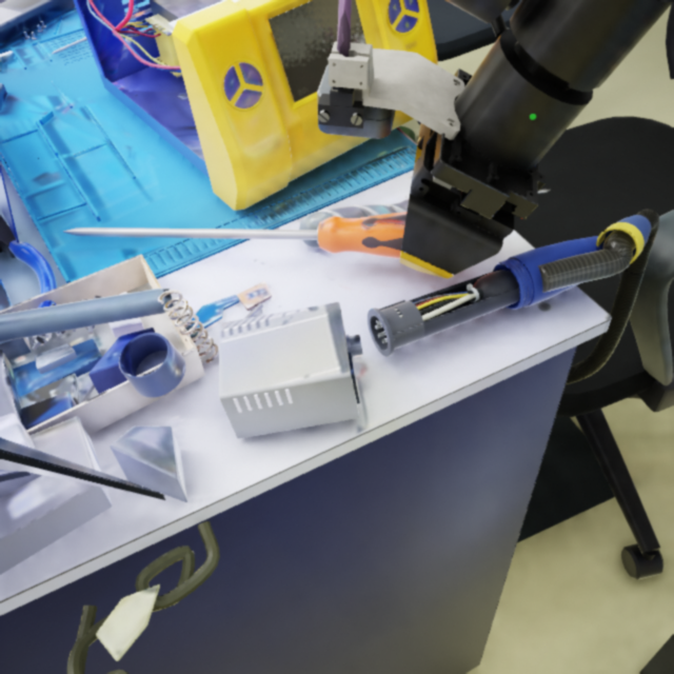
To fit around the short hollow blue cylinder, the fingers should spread 3.1 cm.
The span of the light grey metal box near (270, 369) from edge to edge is 7.2 cm.
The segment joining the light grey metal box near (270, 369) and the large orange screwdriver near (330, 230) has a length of 12.3 cm.
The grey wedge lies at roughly 36.2 cm from the camera.
